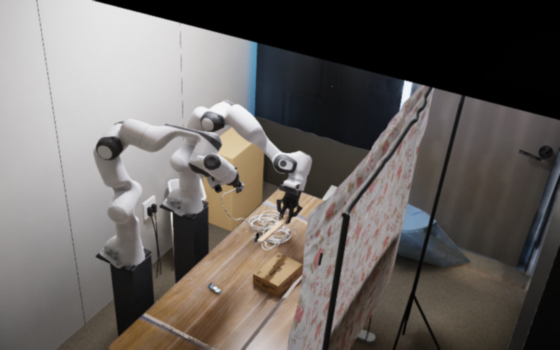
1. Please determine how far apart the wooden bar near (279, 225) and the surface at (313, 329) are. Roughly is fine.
0.7 meters
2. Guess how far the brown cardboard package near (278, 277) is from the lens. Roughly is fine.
3.0 meters
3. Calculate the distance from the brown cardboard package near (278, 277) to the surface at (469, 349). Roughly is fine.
1.6 meters
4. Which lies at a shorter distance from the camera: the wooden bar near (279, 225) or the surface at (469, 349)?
the wooden bar near (279, 225)
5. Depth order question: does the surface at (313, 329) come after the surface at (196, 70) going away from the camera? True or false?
false
